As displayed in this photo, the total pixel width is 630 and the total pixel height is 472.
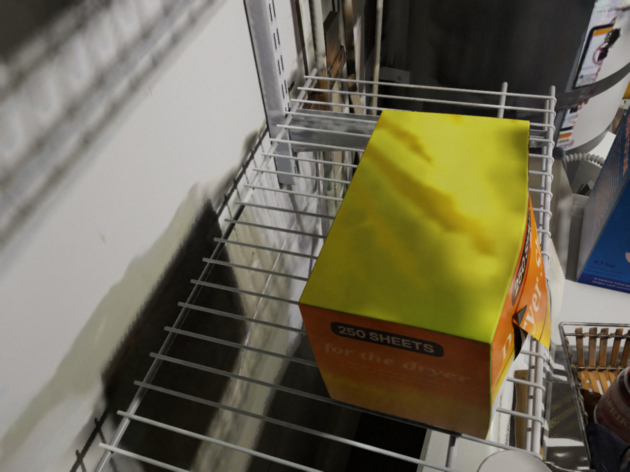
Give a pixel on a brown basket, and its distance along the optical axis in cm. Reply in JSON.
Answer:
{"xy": [591, 370], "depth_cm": 69.6}

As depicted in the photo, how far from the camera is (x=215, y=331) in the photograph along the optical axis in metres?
0.614

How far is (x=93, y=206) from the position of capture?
37.3 cm

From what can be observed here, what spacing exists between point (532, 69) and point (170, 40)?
2.232ft

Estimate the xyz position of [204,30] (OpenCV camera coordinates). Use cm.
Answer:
(-10.0, -18.7, 47.9)

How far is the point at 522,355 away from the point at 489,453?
13.7cm

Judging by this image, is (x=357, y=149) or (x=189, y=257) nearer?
(x=189, y=257)

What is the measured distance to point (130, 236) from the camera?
1.385 ft

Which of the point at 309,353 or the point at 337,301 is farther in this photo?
the point at 309,353

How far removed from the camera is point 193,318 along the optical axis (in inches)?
21.80

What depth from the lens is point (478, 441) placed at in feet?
1.179

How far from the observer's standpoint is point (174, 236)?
1.601 ft

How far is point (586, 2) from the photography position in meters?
0.800

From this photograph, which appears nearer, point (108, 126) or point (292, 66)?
point (108, 126)

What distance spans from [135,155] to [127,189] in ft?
0.090

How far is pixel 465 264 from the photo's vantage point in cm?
29.0

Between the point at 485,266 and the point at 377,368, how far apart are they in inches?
3.52

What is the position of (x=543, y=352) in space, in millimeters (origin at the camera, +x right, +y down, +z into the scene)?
(172, 88, 399)
